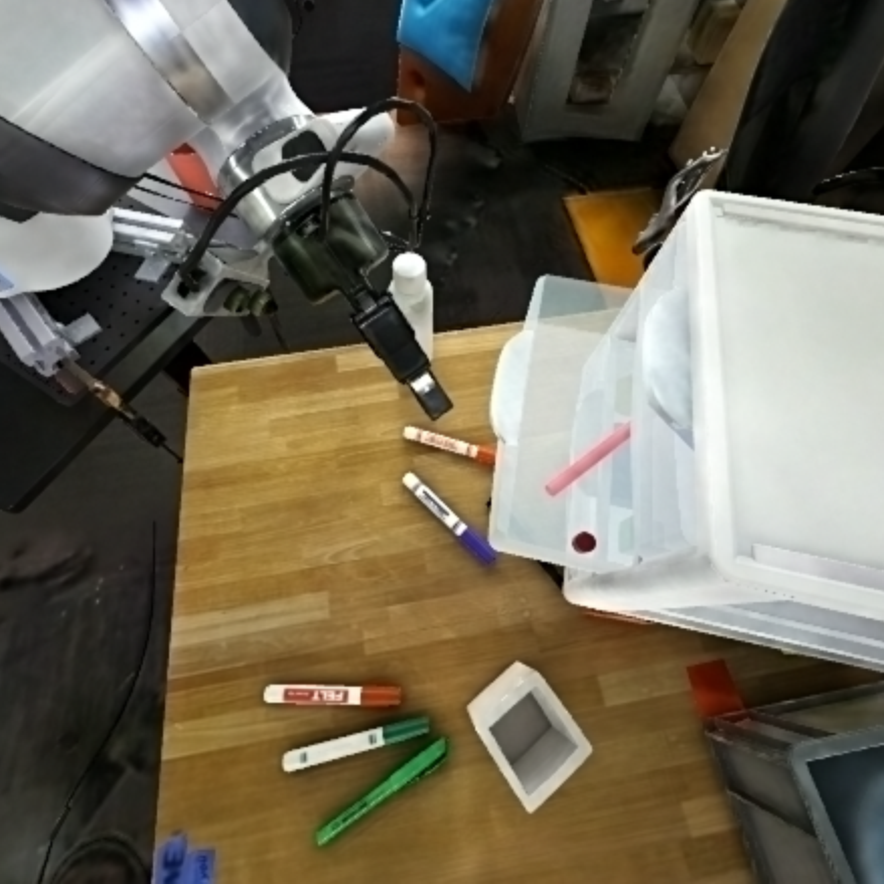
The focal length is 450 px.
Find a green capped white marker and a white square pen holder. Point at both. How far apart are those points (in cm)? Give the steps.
Green capped white marker: pixel (365, 744), depth ≈ 41.8 cm
White square pen holder: pixel (526, 756), depth ≈ 41.3 cm
Gap in the image plane ≈ 14.8 cm
Depth gap = 41.8 − 41.3 = 0.5 cm
Distance = √(gap in the image plane² + depth gap²) = √(14.8² + 0.5²) = 14.8 cm
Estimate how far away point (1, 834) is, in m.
0.97
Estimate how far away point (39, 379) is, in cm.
58.1
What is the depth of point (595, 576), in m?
0.37
